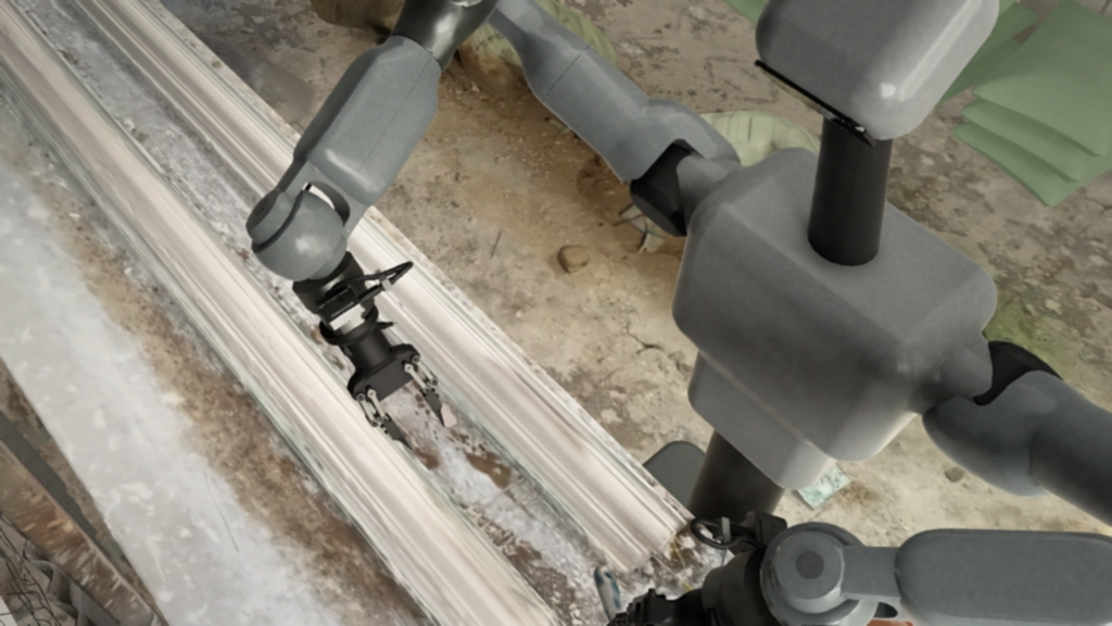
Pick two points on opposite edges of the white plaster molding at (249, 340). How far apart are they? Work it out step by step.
Real size ~ 13.1 cm
Edge pixels: (225, 363), (286, 309)
Apparent size = sqrt((286 - 225)**2 + (363 - 309)**2) = 81 px
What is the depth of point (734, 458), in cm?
125.2
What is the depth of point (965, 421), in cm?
86.2
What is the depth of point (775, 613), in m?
0.73
